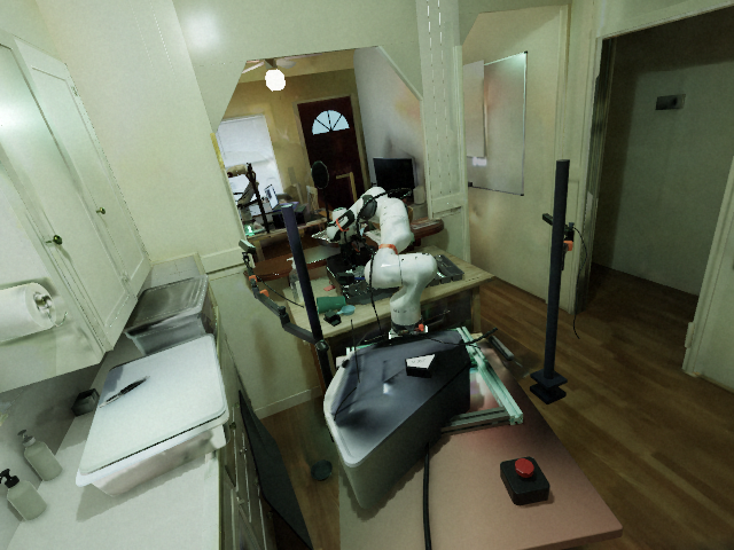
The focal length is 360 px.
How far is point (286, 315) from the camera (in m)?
1.150
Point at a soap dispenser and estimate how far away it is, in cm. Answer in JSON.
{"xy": [36, 455], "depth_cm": 109.2}
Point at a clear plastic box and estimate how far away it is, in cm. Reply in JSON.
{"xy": [192, 325], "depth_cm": 153.0}
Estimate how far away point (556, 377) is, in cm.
118.0
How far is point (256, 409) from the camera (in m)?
2.468
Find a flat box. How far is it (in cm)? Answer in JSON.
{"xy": [139, 472], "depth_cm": 103.1}
